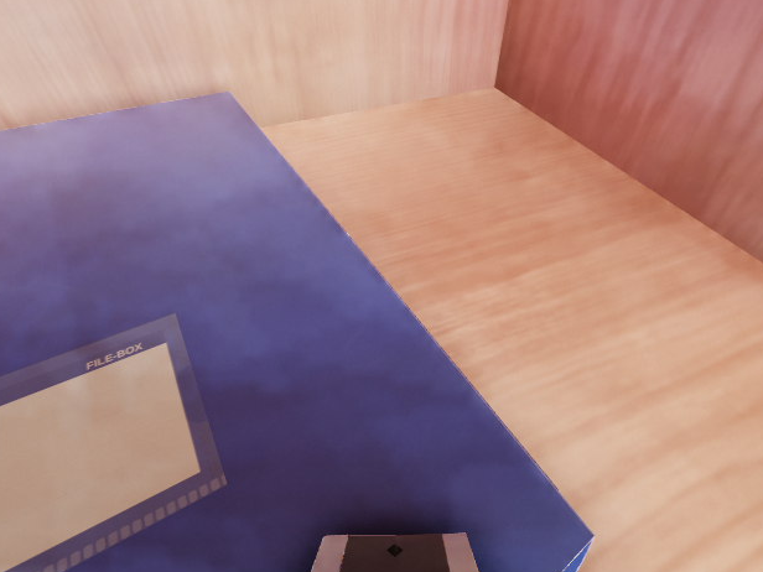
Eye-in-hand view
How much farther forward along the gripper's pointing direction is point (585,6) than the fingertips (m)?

0.167 meters

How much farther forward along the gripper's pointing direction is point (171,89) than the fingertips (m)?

0.181 meters

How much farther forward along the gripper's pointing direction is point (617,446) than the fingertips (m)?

0.060 meters

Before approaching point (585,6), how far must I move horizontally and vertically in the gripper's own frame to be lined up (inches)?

Right: 4.9 inches; up: 10.3 inches

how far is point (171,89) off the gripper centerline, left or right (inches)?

Left: 6.2 inches

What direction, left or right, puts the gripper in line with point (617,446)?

Right

